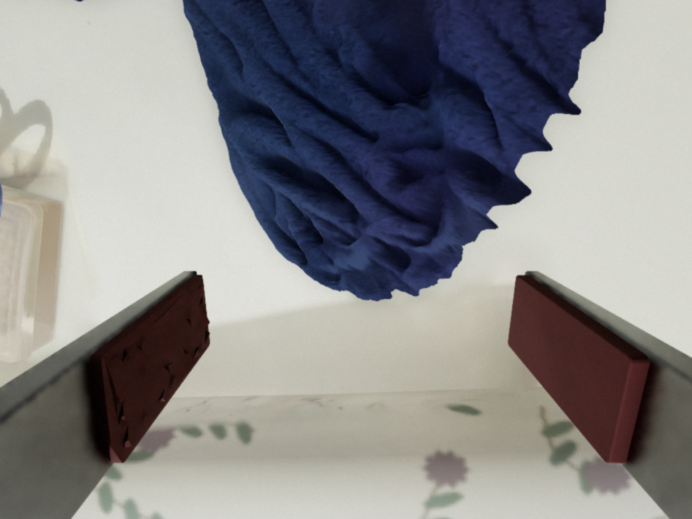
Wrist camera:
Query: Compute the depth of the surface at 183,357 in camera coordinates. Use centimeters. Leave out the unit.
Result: 8.9
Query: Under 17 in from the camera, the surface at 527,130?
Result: Yep.
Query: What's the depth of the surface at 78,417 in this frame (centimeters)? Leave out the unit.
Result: 5.8
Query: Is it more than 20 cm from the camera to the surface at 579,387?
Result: Nope.
